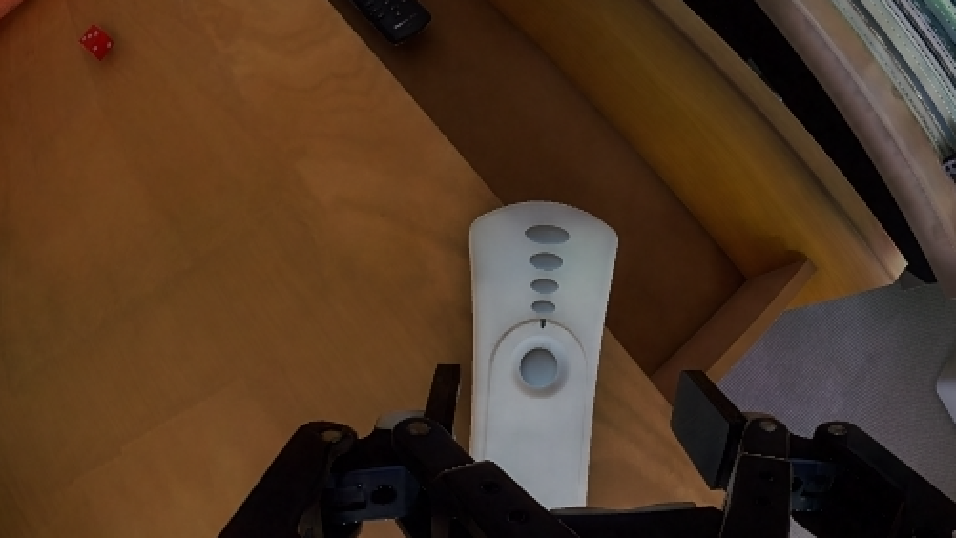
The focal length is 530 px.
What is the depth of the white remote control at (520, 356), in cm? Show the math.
Physical size ≈ 4.7 cm
Edges: (473, 356), (599, 356)
Size in pixels = 599 - 473 = 126 px
Depth = focal length × physical size / size in pixels = 530 × 4.7 / 126 = 19.8 cm
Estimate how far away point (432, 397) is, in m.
0.131
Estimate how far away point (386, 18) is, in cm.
49.0
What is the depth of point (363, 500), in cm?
10.4
